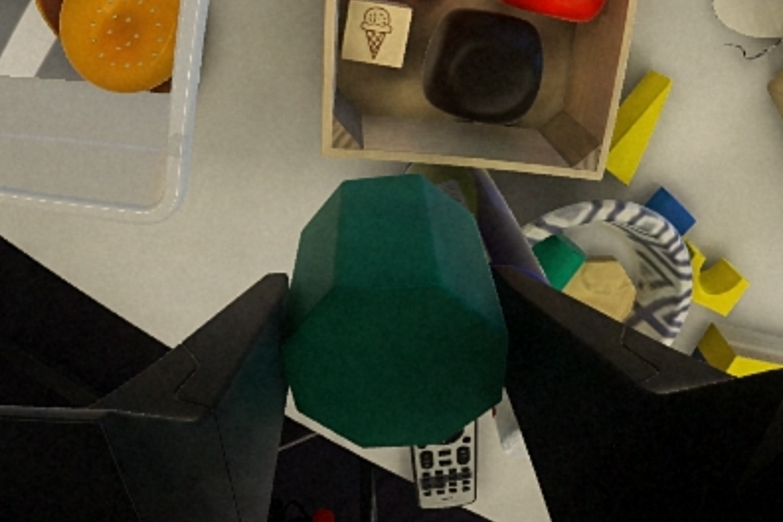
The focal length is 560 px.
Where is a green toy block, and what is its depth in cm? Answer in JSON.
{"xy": [400, 348], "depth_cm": 8.9}
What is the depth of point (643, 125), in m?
0.257
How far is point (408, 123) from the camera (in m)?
0.277
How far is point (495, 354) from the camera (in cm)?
8.9
